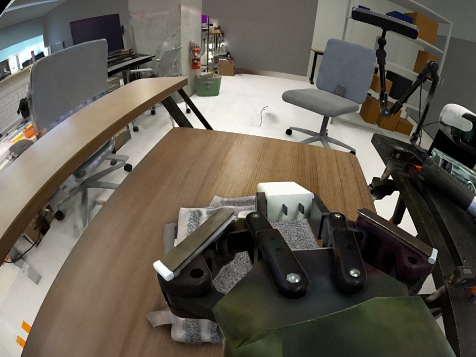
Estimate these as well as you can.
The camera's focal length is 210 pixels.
How far does the black cylinder at (456,192) sit to either side of the jaws? Answer in centimeters.
Answer: 31.6 centimetres to the right.
From the tips of the fingers, how far forward along the approach axis is the black cylinder at (456,192)? Answer in centimeters.
Answer: Approximately 6.5 centimetres.
